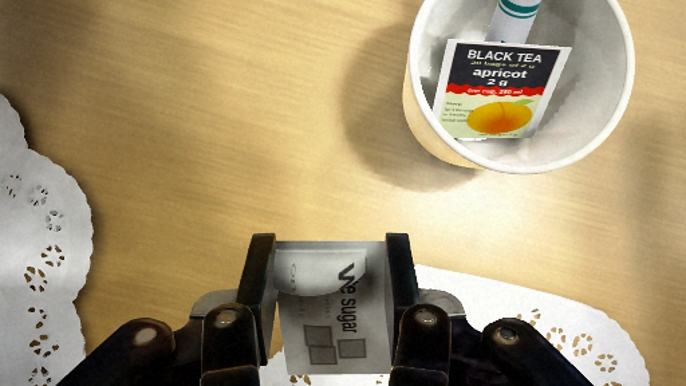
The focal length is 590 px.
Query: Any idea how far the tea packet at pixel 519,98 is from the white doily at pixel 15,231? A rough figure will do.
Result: The real-world distance between the tea packet at pixel 519,98 and the white doily at pixel 15,231 is approximately 27 cm.
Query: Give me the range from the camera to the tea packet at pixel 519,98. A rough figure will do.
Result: From the viewpoint of this photo, the tea packet at pixel 519,98 is 29 cm away.
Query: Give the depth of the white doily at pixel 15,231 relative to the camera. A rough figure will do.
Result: From where the picture was taken, the white doily at pixel 15,231 is about 32 cm away.
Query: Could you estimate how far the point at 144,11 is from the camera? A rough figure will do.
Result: By my estimate, the point at 144,11 is 32 cm from the camera.
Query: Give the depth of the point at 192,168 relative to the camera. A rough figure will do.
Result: The depth of the point at 192,168 is 32 cm.
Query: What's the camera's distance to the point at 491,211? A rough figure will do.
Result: The scene depth at the point at 491,211 is 33 cm.
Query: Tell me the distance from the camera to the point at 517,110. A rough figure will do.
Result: The distance from the camera to the point at 517,110 is 29 cm.
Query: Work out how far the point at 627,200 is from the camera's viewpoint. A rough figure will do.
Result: Relative to the camera, the point at 627,200 sits at a depth of 33 cm.
